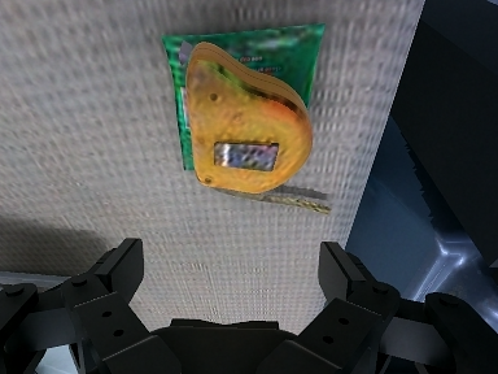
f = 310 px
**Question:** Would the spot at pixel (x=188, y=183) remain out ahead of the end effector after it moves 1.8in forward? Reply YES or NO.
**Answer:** YES.

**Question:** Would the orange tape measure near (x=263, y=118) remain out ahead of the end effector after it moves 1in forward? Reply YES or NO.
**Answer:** NO.

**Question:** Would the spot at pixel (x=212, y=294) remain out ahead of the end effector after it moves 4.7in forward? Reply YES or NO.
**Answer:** YES.

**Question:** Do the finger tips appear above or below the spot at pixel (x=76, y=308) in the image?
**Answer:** In the image, the finger tips are above the spot at pixel (x=76, y=308).

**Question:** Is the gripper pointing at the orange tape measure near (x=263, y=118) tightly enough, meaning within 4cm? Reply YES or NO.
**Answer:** NO.

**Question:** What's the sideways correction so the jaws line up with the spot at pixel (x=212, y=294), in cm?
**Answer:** That's 2.6cm left.

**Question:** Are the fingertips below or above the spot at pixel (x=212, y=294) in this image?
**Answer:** In the image, the fingertips are above the spot at pixel (x=212, y=294).

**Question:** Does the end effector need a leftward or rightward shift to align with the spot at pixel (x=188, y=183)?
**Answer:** The spot at pixel (x=188, y=183)? left.

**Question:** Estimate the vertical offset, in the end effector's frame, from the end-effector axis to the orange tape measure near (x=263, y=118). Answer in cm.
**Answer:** Move the gripper 6.5cm up.

